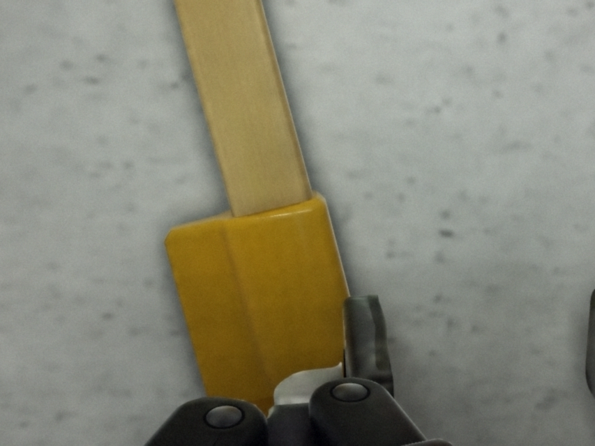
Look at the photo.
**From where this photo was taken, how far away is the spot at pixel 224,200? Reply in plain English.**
Relative to the camera, the spot at pixel 224,200 sits at a depth of 18.6 centimetres.

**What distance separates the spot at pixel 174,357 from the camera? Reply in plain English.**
The spot at pixel 174,357 lies at roughly 19.7 centimetres from the camera.

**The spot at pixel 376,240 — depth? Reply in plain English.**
Along the camera's viewing axis, the spot at pixel 376,240 is 18.9 centimetres out.

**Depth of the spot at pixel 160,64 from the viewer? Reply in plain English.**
Along the camera's viewing axis, the spot at pixel 160,64 is 17.7 centimetres out.

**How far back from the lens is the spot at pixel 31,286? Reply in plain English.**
The distance between the lens and the spot at pixel 31,286 is 19.2 centimetres.

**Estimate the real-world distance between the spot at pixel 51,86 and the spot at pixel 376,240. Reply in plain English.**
A straight line from the spot at pixel 51,86 to the spot at pixel 376,240 would be 7.7 centimetres long.

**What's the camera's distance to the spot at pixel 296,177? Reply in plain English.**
Seen from the camera, the spot at pixel 296,177 lies at a depth of 17.7 centimetres.

